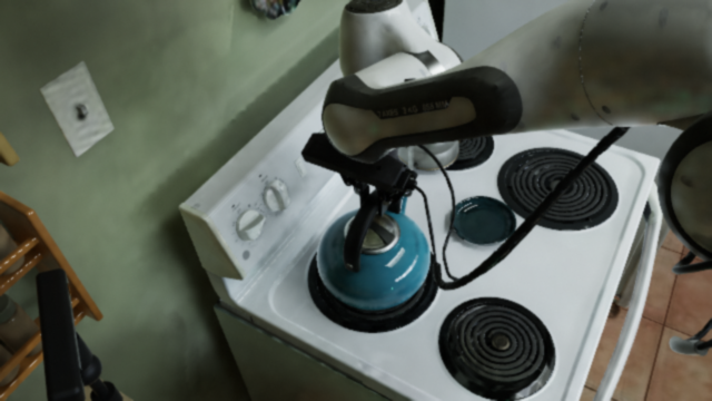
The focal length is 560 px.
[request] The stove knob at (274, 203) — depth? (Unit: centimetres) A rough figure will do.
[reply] Close to 94 cm.
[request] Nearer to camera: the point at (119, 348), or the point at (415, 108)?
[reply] The point at (415, 108) is closer.
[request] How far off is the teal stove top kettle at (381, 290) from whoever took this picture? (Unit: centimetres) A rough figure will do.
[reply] 91 cm from the camera.
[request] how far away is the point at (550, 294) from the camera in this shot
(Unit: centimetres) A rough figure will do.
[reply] Its depth is about 101 cm.
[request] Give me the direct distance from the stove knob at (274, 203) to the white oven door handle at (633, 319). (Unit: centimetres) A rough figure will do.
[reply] approx 69 cm
